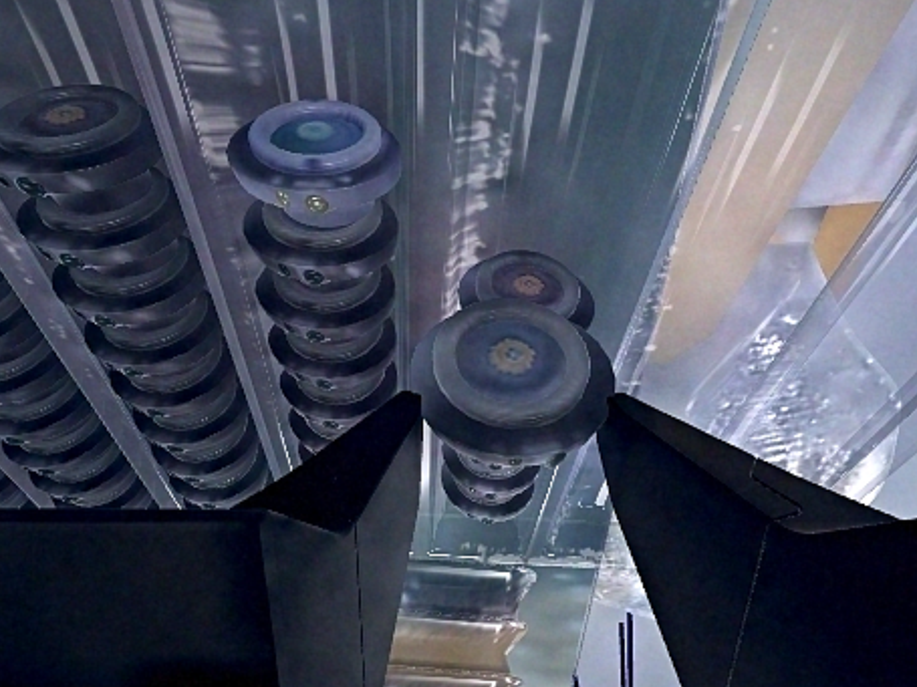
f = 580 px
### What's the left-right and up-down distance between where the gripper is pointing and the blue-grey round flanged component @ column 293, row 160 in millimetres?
43 millimetres left, then 46 millimetres up

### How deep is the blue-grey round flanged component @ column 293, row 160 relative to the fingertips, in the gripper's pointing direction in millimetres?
28 millimetres

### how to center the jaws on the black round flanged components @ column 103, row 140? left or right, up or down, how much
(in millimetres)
85 millimetres left, then 50 millimetres up

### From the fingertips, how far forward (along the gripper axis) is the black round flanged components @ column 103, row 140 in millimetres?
34 millimetres

